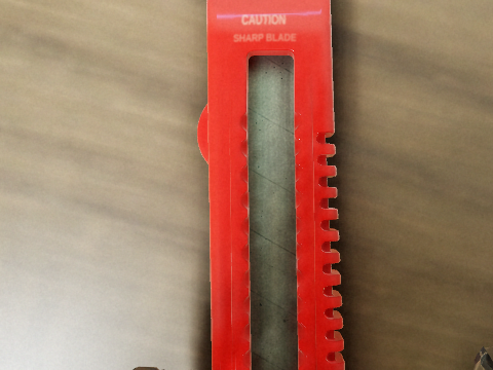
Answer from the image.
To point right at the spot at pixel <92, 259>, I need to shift 2 in left and 0 in up.
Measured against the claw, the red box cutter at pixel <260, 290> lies left.
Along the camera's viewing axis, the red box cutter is 4 in out.
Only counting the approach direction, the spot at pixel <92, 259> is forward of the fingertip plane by 1 in.
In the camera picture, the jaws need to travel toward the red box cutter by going up.
